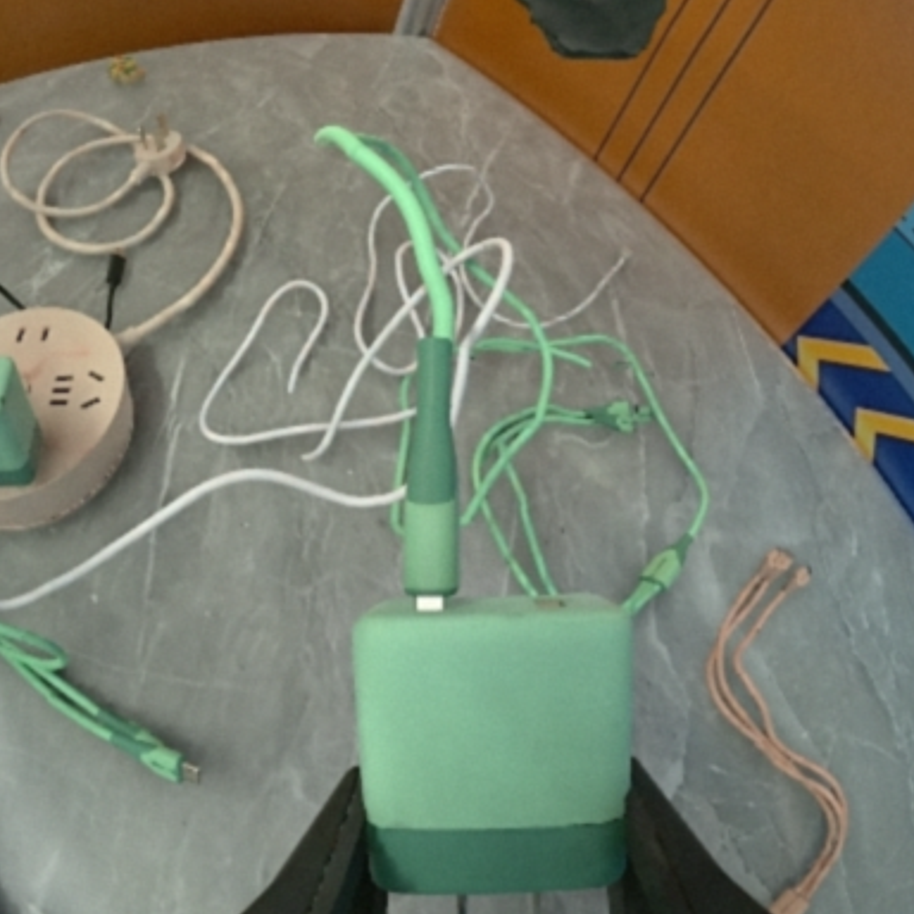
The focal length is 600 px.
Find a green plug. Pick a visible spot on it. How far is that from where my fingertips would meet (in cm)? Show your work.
Where the fingertips would meet: pixel (495, 793), depth ≈ 9.4 cm
Green plug: pixel (520, 789), depth ≈ 7.7 cm
Forward = object depth − fingertip depth = 7.7 − 9.4 = -1.7 cm
Right of the fingertips ≈ 0.3 cm
Down from the fingertips ≈ -1.0 cm
Total distance = √(forward² + right² + down²) = √((-1.7)² + 0.3² + (-1.0)²) = 2.0 cm
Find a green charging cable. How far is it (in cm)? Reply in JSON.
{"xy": [648, 586], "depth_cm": 26.3}
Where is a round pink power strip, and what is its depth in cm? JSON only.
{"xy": [79, 370], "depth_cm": 20.4}
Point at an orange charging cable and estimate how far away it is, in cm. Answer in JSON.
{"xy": [793, 903], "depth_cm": 20.4}
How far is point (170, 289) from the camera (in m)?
0.277
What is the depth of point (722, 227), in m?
0.484
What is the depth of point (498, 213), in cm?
40.3
